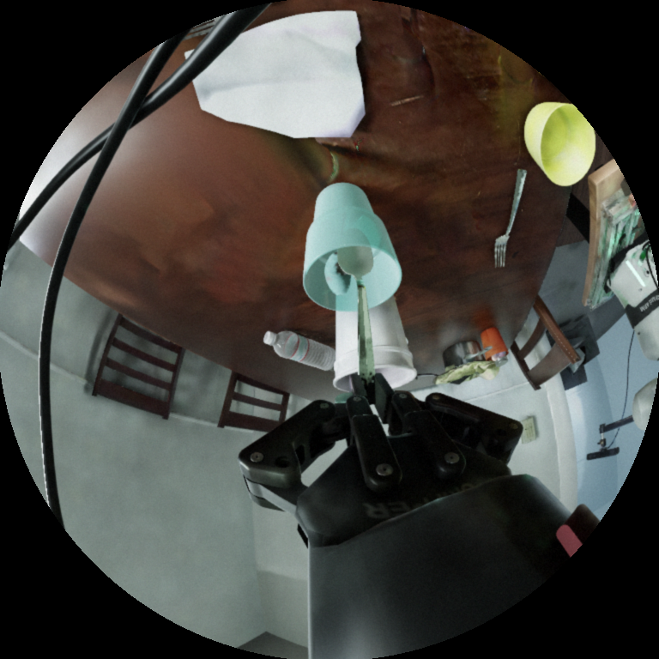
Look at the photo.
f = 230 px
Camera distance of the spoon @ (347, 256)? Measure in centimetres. approximately 20.8 cm
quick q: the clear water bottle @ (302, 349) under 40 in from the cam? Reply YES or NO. YES
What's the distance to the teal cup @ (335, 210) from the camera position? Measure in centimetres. approximately 18.6 cm
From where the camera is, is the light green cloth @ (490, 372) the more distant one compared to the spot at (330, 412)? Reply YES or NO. YES
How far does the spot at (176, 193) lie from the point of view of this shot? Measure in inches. approximately 8.5 in
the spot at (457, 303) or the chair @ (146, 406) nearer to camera the spot at (457, 303)
